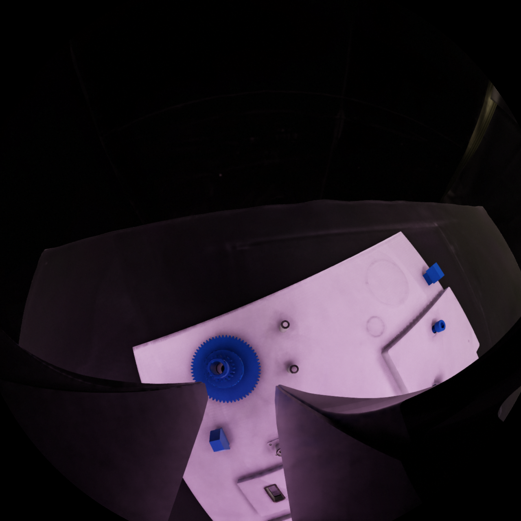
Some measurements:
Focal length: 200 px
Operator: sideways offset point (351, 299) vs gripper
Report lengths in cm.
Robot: 11 centimetres to the right
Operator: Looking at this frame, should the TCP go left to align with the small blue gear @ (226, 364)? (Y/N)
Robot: Y
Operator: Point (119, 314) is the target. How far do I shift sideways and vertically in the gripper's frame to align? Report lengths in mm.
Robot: 158 millimetres to the left, then 25 millimetres down
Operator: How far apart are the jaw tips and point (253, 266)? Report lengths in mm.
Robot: 159 millimetres
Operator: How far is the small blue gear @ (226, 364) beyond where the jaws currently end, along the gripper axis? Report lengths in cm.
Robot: 5 centimetres
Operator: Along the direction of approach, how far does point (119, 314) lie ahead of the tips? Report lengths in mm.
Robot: 110 millimetres
